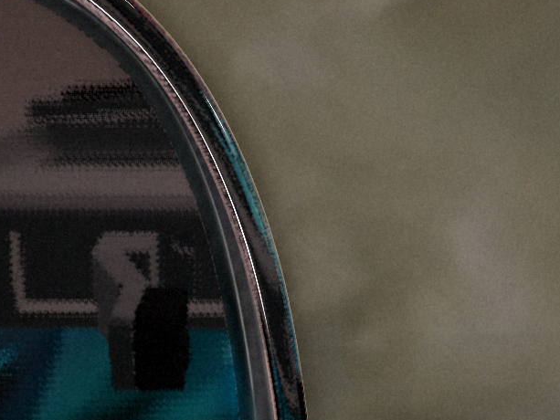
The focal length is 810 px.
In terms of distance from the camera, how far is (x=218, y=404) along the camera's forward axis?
0.15m

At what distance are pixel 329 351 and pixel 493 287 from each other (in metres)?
0.03

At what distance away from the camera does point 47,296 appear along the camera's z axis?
14.2 centimetres

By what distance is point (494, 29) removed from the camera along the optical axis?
129mm

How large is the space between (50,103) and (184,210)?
2.8cm

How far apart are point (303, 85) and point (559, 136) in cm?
4.3

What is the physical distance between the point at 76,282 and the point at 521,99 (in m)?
0.08

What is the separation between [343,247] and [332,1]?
42 millimetres

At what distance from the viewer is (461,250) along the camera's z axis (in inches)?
5.58

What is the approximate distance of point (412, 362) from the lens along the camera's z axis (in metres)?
0.15

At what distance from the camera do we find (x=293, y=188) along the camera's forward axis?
0.14m

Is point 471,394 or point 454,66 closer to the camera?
point 454,66

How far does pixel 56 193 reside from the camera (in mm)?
135

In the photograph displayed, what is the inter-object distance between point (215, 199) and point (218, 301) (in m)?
0.02

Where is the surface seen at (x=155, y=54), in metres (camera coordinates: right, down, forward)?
(-0.016, -0.021, 0.108)

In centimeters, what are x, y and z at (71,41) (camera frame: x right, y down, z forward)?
(-3.3, -2.6, 12.7)

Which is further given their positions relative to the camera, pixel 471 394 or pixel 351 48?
pixel 471 394

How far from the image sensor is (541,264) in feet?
0.47

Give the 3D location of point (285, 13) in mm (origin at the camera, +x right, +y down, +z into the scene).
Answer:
(1, -31, 128)

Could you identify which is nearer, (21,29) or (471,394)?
(21,29)

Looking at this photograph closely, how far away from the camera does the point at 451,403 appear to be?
152 mm
